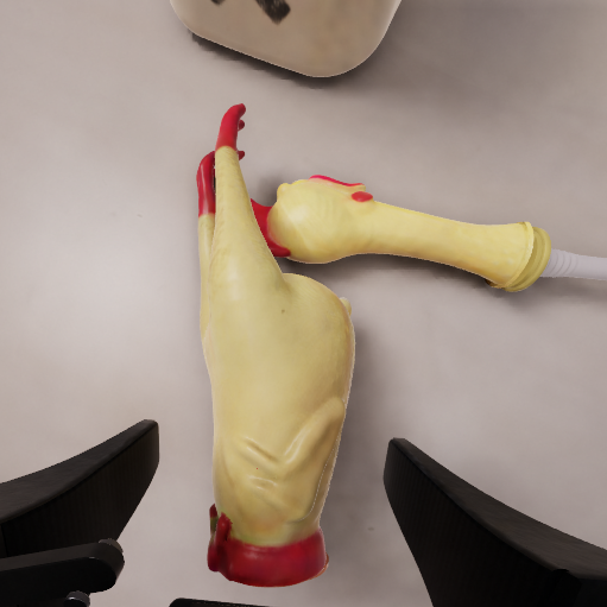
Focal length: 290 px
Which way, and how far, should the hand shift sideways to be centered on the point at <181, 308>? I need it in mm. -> 61mm left or so.
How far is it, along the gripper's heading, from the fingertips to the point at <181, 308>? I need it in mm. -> Around 79mm to go.
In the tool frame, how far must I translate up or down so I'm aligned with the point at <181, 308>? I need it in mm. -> Move 48mm up.
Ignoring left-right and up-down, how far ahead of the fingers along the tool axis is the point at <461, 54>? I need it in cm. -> Approx. 14.6cm.
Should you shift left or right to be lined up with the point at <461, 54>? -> I'd say right.
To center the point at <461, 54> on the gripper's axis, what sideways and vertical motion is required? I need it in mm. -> Move 126mm right and 216mm up.
